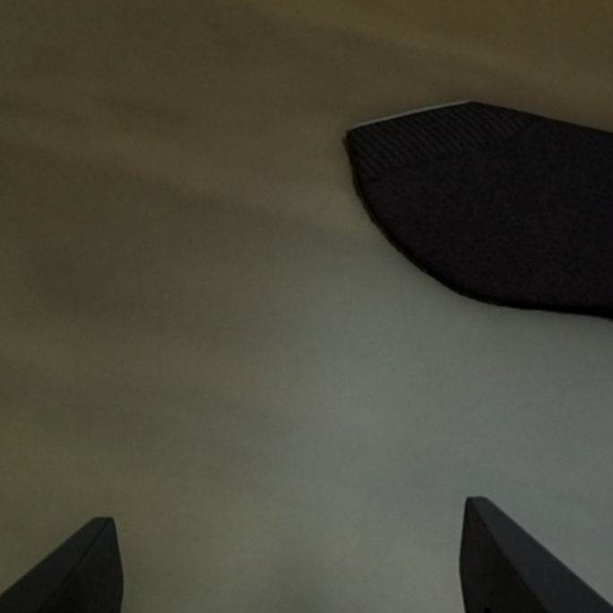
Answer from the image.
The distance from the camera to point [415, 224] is twenty-one centimetres.
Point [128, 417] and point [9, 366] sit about four centimetres from each other.
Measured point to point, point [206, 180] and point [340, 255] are five centimetres apart.
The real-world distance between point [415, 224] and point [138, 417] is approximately nine centimetres.
